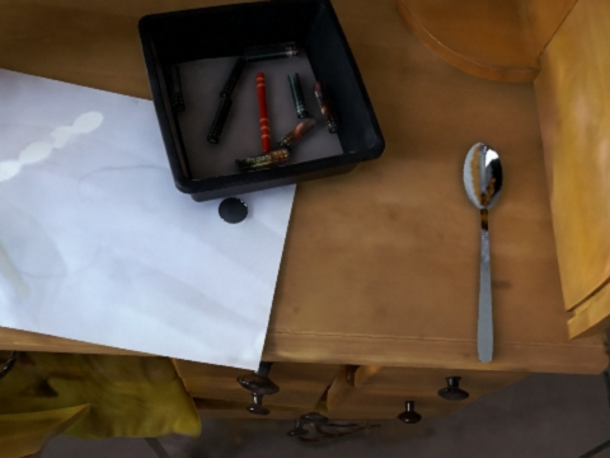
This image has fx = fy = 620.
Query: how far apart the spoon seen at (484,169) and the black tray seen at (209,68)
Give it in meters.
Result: Approximately 0.270 m
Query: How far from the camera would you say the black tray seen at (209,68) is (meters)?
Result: Approximately 0.578 m
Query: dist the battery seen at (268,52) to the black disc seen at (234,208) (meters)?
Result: Approximately 0.156 m
